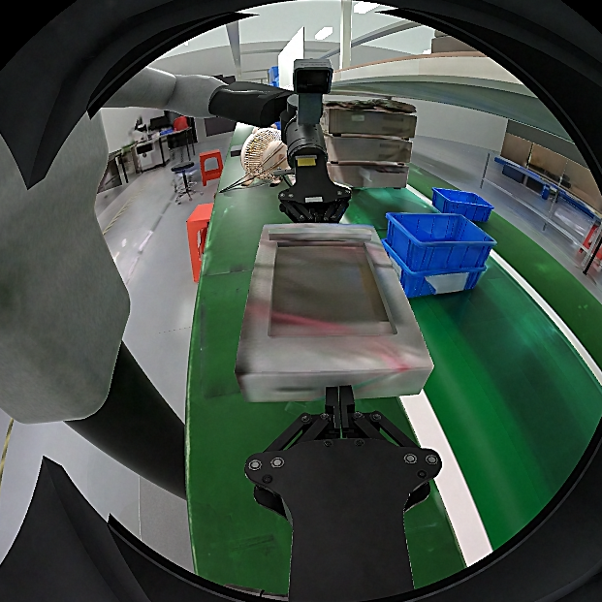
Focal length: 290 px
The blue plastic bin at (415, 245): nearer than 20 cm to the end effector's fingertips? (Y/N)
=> N
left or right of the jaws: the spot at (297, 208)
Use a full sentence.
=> With the gripper as reference, the spot at (297, 208) sits to the left.
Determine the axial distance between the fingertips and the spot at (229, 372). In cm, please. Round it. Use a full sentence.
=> The spot at (229, 372) lies ahead of the gripper tips, along the gripper axis, by 19 cm.
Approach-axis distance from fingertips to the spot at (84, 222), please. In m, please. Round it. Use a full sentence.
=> Ignoring sideways offset, the spot at (84, 222) is ahead of the fingertips along the approach axis by 0.06 m.
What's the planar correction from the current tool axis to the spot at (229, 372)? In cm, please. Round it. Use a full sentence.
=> In the gripper's frame, pointing the fingers straight at the spot at (229, 372) calls for a shift of 15 cm left and 13 cm down.
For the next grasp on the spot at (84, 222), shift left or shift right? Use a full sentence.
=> The spot at (84, 222) lies to the gripper's left.
